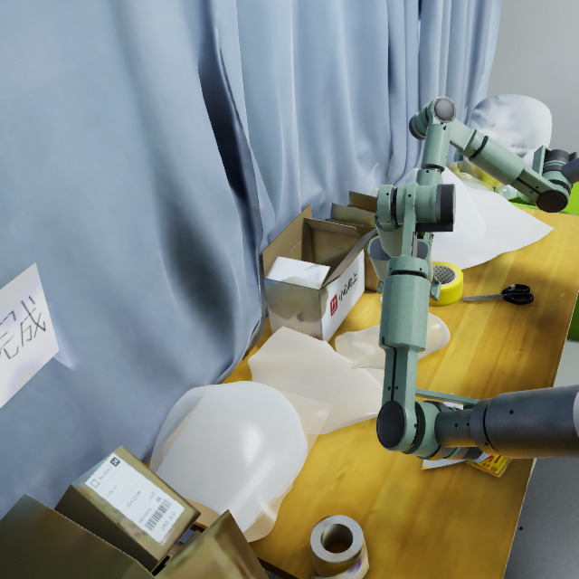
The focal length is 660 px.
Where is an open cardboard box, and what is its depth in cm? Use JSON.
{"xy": [311, 287], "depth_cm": 128.8}
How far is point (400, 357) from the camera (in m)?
0.853
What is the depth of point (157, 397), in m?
1.084
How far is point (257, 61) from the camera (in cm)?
111.2
